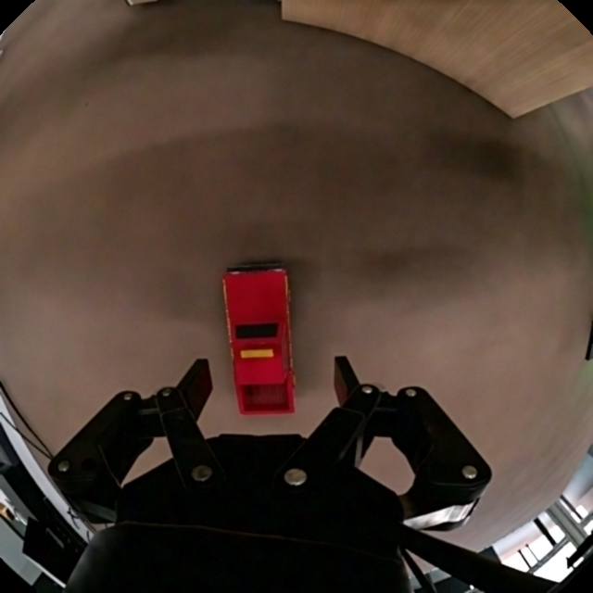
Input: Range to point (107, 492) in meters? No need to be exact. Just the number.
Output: 0.06
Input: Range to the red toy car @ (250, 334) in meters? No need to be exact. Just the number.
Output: 0.18
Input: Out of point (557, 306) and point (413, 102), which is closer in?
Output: point (413, 102)
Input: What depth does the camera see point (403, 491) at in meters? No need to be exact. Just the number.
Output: 0.27
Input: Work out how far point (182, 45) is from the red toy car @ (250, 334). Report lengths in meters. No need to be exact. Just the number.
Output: 0.27
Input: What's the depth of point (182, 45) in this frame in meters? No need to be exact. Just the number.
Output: 0.16
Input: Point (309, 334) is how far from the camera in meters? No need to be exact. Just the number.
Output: 0.22
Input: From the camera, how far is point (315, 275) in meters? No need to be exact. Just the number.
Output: 0.21
